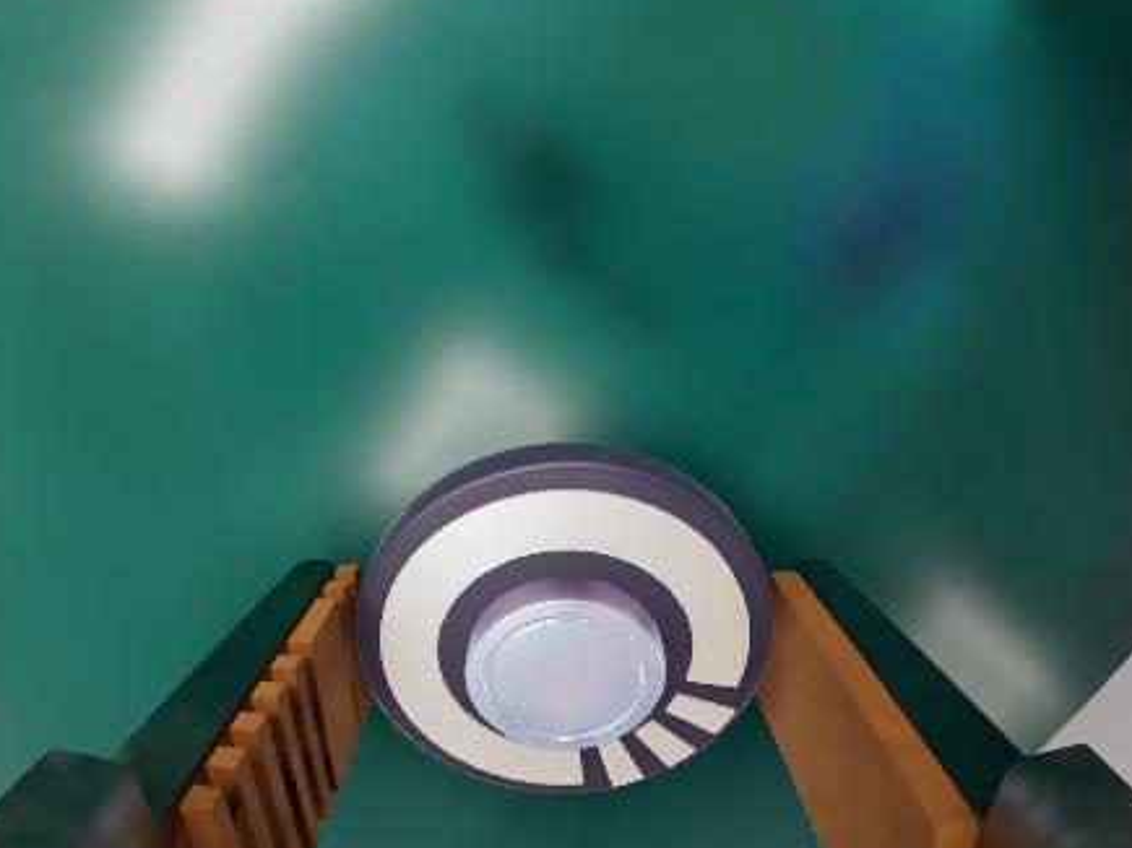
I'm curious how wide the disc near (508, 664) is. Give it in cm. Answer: 4.0
